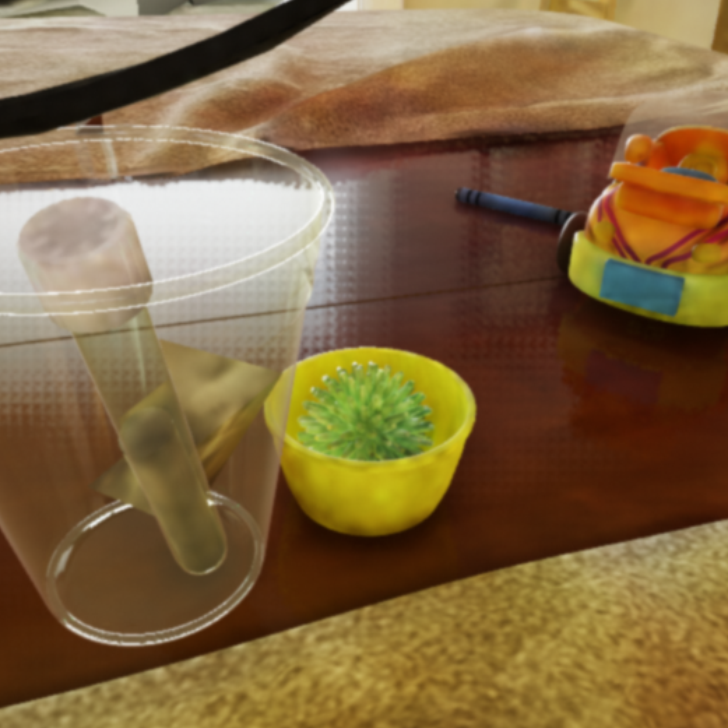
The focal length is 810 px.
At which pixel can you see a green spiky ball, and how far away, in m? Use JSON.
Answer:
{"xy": [372, 408], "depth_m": 0.221}

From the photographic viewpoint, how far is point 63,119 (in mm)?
107

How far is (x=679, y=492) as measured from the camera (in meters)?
0.246

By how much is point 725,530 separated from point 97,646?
16.3 cm

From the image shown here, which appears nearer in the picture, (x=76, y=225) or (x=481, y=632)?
(x=76, y=225)

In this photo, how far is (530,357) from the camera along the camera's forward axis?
314mm

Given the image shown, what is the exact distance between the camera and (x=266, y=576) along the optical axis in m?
0.217

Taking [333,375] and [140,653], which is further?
[333,375]

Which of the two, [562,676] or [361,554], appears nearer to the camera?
[562,676]

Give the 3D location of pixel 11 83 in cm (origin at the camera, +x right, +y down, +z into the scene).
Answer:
(-27.8, -22.2, 65.0)

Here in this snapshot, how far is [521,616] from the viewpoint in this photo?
0.190 m

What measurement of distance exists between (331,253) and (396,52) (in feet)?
1.510

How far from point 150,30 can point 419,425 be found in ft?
2.540

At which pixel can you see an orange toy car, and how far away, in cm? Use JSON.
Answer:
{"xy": [710, 224], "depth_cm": 30.3}

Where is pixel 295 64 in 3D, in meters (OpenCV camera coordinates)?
(-0.060, -0.261, 0.709)

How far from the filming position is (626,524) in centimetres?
23.4

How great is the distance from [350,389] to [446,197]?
263mm

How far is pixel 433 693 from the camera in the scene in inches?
6.74

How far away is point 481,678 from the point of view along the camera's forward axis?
0.571 feet

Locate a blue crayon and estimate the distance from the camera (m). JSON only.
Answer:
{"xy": [556, 217], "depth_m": 0.425}
